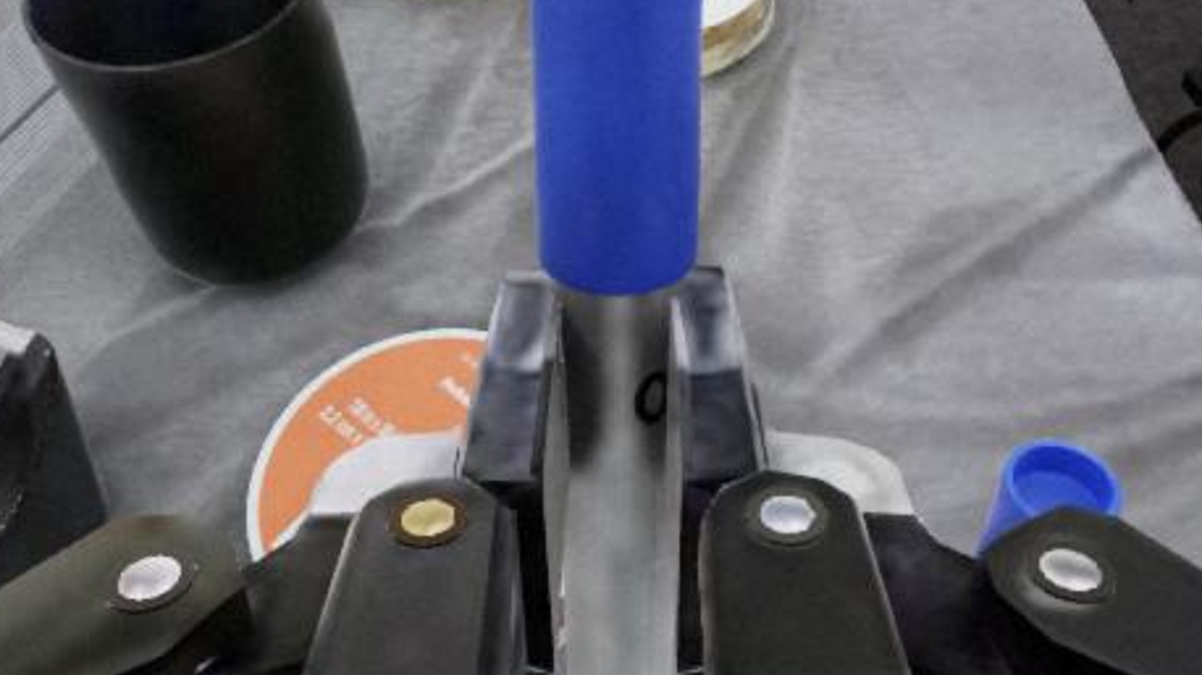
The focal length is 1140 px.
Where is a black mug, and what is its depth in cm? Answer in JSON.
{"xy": [219, 80], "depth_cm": 31.1}
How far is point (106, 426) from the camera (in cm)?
34.7
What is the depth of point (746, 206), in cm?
40.6
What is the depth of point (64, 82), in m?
0.32
